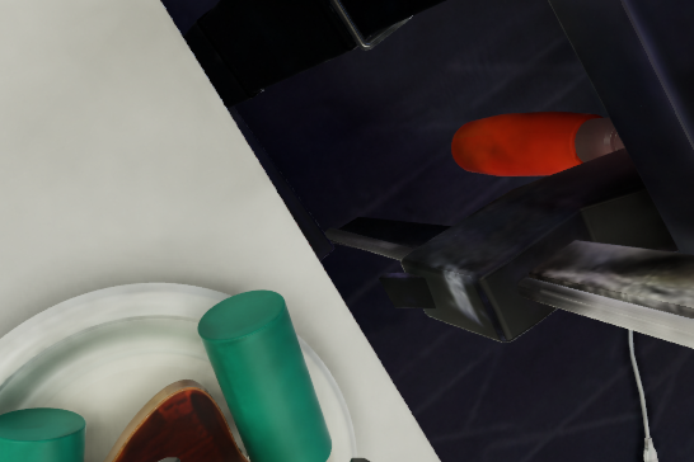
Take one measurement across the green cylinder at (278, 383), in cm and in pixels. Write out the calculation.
True size ≈ 2.9 cm
Edge pixels: (226, 401), (309, 373)
Apparent size = √((309 − 226)² + (401 − 373)²) = 88 px
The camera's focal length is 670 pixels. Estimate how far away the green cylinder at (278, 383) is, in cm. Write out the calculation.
Depth = focal length × true size ÷ apparent size = 670 × 2.9 ÷ 88 = 22.1 cm
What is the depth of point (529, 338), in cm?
121.5
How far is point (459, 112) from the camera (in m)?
1.116
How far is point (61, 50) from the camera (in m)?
0.218
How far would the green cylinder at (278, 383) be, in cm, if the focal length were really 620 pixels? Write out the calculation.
Depth = focal length × true size ÷ apparent size = 620 × 2.9 ÷ 88 = 20.4 cm
